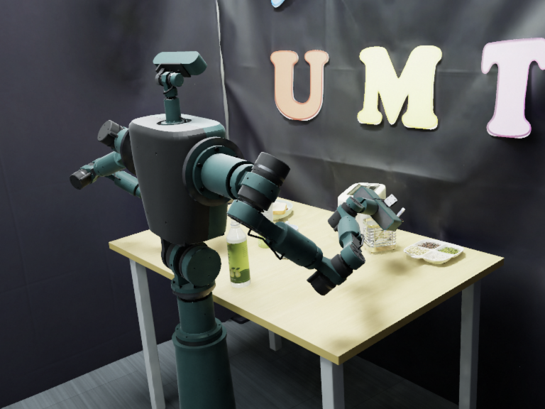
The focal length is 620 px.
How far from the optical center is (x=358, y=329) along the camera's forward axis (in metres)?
1.611

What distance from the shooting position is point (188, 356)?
1.740 meters

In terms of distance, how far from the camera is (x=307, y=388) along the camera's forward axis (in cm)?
265.5

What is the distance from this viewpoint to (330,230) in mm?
2325

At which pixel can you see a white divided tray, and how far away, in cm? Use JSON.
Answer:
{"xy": [438, 262], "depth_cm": 194.5}

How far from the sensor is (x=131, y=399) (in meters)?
2.665

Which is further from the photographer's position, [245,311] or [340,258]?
[245,311]

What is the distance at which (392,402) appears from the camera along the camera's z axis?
8.259 ft

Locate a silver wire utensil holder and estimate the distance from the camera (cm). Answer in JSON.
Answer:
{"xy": [384, 246], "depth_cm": 208.0}

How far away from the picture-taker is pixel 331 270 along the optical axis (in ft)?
4.881

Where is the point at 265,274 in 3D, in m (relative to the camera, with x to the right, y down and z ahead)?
(-0.022, 0.224, 1.984)

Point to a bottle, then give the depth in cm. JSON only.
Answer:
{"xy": [240, 239], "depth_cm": 185.2}

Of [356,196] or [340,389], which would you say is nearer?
[340,389]

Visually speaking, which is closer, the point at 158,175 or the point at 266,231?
the point at 266,231

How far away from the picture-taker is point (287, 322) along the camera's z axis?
5.490 ft

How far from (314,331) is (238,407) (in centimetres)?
109.9

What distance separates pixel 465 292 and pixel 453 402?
2.303ft

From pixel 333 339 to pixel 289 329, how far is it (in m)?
0.130

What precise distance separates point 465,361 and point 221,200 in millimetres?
1106

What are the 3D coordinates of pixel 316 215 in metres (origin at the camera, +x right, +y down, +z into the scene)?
(0.179, 0.044, 2.499)
